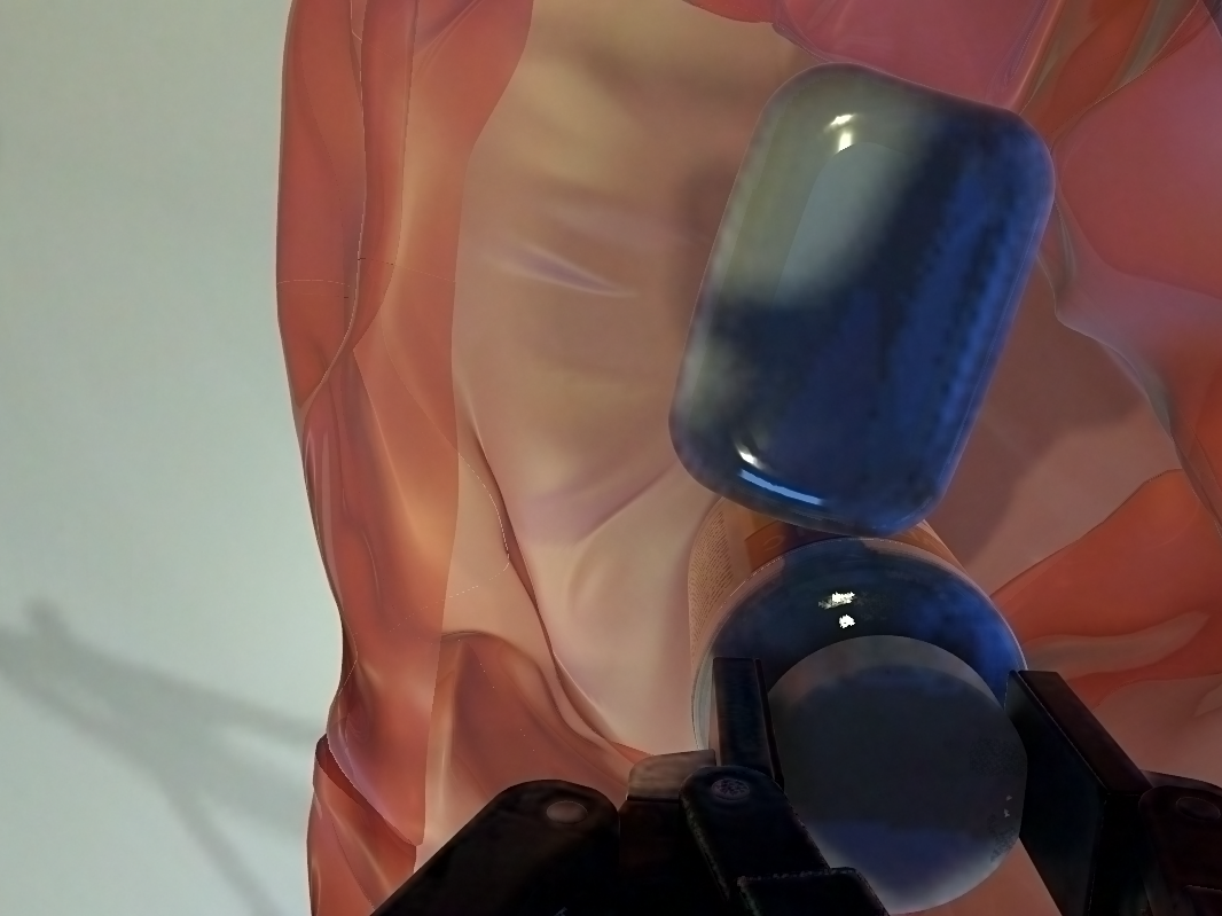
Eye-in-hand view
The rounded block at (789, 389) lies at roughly 0.142 meters from the camera.
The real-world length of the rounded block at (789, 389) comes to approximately 0.059 meters.
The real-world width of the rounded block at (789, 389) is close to 0.041 meters.
